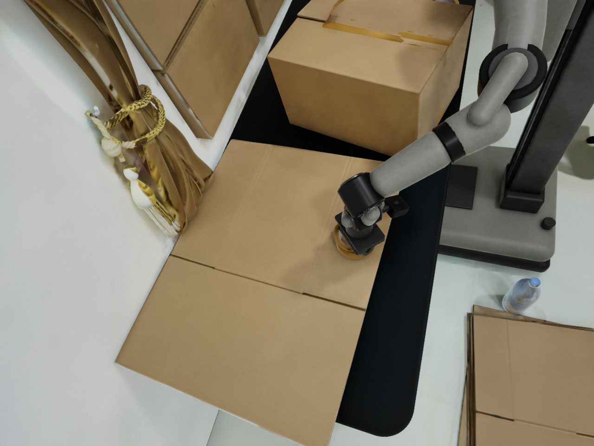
[INFO] depth to the blue water bottle at (x=517, y=304): 135.3cm.
[INFO] depth to the surface at (x=529, y=182): 132.1cm.
[INFO] depth to the brown cardboard box at (x=381, y=112): 93.9cm.
[INFO] depth to the curtain tieback rope at (x=115, y=147): 78.4cm.
[INFO] depth to the surface at (x=246, y=243): 101.3cm.
[INFO] depth to the surface at (x=103, y=146): 77.8cm.
[INFO] lens-to-surface at (x=449, y=226) distance: 146.9cm.
[INFO] viewer distance to the surface at (x=339, y=101): 99.1cm.
